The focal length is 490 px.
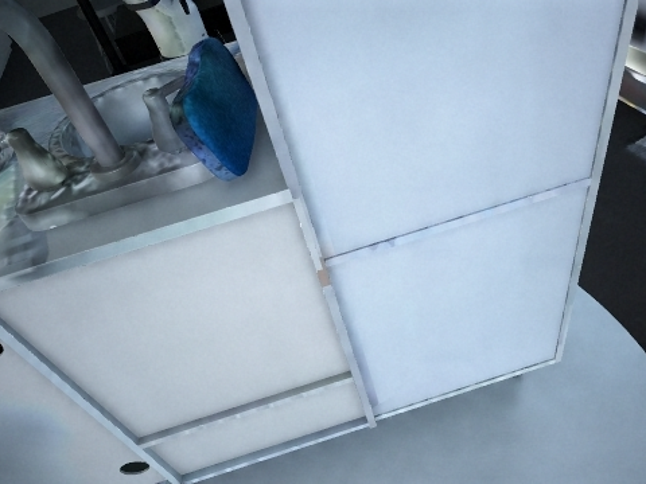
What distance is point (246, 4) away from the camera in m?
0.27

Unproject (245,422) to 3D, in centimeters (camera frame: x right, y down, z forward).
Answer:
(-8.7, 20.5, 56.3)

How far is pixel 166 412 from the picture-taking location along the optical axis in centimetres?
51.5

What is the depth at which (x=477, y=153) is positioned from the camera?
0.38 m

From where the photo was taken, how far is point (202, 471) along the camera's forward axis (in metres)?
0.61

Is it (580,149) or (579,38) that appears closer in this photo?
(579,38)

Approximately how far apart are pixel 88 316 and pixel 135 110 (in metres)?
0.25

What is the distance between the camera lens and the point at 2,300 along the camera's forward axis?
373mm

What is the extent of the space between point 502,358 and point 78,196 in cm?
48.3

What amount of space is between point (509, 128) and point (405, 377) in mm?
318

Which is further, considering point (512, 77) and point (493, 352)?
point (493, 352)

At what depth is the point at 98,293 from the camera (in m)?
0.39

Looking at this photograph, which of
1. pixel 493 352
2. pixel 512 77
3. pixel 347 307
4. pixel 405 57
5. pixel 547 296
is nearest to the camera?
pixel 405 57

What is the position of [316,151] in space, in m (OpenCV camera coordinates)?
(-0.004, -0.063, 0.344)

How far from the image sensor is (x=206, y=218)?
0.35 meters

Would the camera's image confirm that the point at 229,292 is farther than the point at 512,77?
Yes

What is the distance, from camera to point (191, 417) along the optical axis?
53.2 cm

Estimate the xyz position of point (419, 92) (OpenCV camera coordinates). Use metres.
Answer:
(0.065, -0.101, 0.330)

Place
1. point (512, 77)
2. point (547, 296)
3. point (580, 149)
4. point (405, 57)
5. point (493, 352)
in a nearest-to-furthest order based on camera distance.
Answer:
point (405, 57) < point (512, 77) < point (580, 149) < point (547, 296) < point (493, 352)

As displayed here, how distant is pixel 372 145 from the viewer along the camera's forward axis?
0.35 metres

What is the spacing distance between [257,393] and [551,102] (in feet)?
1.29

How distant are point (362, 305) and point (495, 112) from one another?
21.0 centimetres

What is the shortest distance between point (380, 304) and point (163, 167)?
23.0 centimetres
